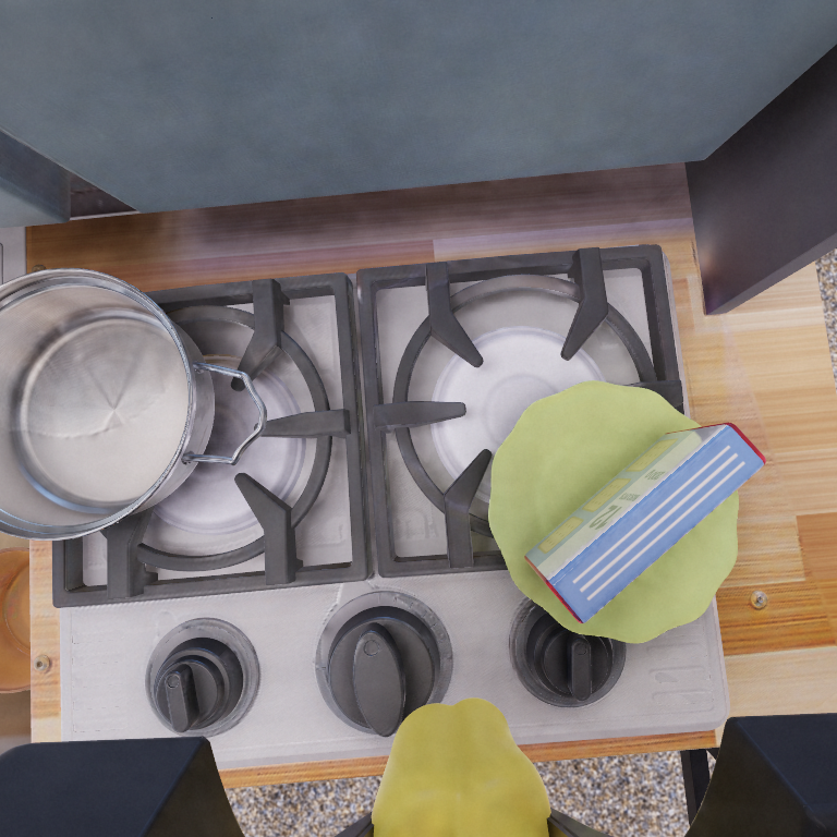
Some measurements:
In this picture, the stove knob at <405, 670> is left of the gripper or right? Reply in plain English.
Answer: Aligning the TCP with the stove knob at <405, 670> requires a shift to the left.
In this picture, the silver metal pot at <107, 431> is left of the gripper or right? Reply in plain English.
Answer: Aligning the TCP with the silver metal pot at <107, 431> requires a shift to the left.
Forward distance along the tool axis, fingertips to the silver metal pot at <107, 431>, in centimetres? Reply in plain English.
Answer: Measured along the approach axis, the fingertips are short of the silver metal pot at <107, 431> by 9.5 cm.
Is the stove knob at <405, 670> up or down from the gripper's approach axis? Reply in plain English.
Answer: In the end effector's frame, pointing straight at the stove knob at <405, 670> requires the gripper to move down.
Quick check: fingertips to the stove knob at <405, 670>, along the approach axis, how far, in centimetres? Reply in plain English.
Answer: The fingertips would come level with the stove knob at <405, 670> after a forward move of 7.1 cm.
